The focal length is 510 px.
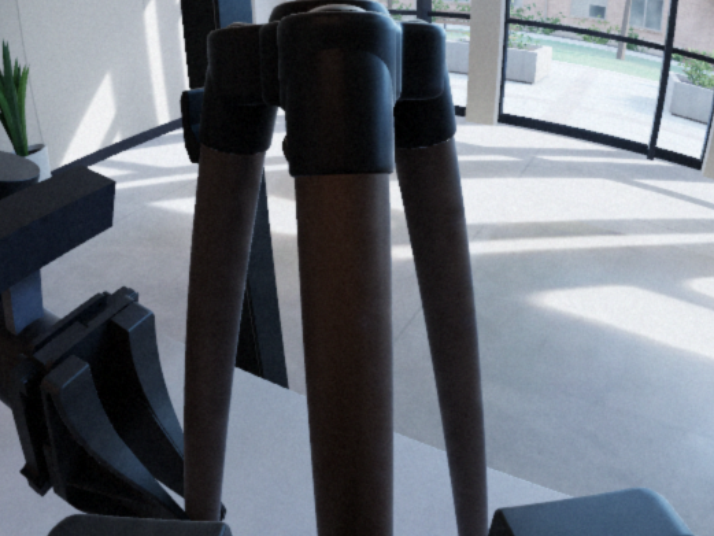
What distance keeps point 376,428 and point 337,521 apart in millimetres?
25

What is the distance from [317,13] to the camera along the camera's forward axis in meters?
0.086

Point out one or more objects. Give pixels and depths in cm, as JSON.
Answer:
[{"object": "tripod", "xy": [309, 62], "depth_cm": 8.9}]

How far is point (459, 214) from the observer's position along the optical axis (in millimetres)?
153

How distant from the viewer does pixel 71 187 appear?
206mm

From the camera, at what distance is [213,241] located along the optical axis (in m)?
0.146

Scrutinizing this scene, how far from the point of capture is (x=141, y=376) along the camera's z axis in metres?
0.226

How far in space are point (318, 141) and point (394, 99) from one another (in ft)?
0.064

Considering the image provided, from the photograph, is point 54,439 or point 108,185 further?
point 108,185

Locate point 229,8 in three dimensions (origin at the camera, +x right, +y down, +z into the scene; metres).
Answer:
(-0.146, -0.305, 0.538)

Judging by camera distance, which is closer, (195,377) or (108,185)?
(195,377)

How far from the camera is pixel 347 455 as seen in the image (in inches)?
3.96

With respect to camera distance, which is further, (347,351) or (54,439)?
(54,439)

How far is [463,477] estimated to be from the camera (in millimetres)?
225

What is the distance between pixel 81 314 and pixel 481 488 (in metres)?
0.210

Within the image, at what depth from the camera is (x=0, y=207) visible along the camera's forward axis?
0.581 ft

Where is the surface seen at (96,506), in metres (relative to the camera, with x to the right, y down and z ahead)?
(-0.138, 0.124, 0.226)

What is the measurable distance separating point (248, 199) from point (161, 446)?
0.531 feet
